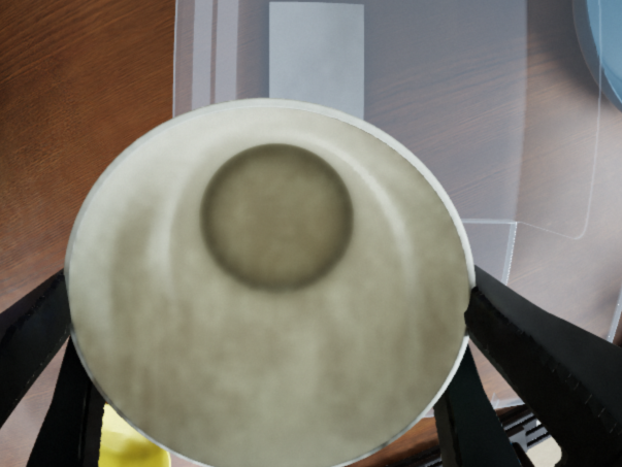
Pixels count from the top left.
Question: Checking: how far is point (366, 172) from my camera right now (millimetres)? Tell me briefly.
Answer: It's roughly 110 mm from the lens.

Question: depth of point (558, 457) relative to point (118, 428), how much more
[millimetres] Tell me briefly.
Answer: 1096 mm farther.

Question: Depth of point (388, 141) from the viewer (millimetres)? Tell me briefly.
Answer: Roughly 68 mm from the viewpoint.

Question: By what amount is point (237, 364) deeper than point (280, 449) (millimetres)? Tell me briefly.
Answer: Around 27 mm, I think.

Question: Where along the depth axis is point (240, 233), counting from the camera (millimetres)? Tell me briefly.
Answer: It's roughly 156 mm from the lens.

